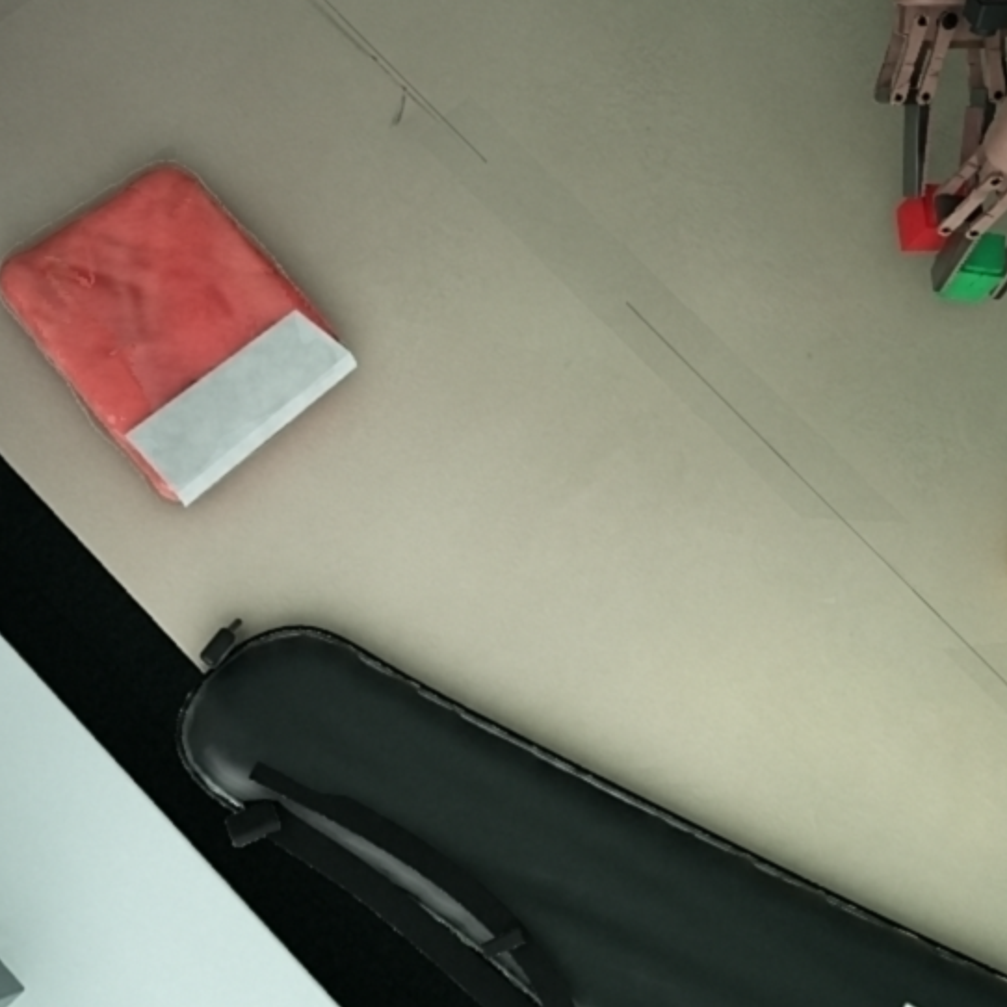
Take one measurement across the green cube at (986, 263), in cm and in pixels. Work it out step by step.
True size ≈ 4.9 cm
Edges: (958, 298), (1005, 241)
Size in the image = √((1005 − 958)² + (298 − 241)²) = 74 px
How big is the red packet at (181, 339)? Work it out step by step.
True size ≈ 20.5 cm
Edges: (72, 209), (268, 443)
Size in the image = √((268 − 72)² + (443 − 209)²) = 305 px
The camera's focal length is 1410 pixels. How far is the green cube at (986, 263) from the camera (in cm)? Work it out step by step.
Distance from the camera = focal length × true size ÷ size in the image = 1410 × 4.9 ÷ 74 = 93.4 cm
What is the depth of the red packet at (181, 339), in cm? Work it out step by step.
Distance from the camera = focal length × true size ÷ size in the image = 1410 × 20.5 ÷ 305 = 94.8 cm
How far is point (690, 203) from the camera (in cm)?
101.7
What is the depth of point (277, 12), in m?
1.02
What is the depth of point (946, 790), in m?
0.93
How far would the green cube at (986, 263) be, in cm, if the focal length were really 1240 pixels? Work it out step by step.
Distance from the camera = focal length × true size ÷ size in the image = 1240 × 4.9 ÷ 74 = 82.1 cm
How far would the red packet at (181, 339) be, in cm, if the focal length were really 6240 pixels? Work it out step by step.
Distance from the camera = focal length × true size ÷ size in the image = 6240 × 20.5 ÷ 305 = 419.4 cm
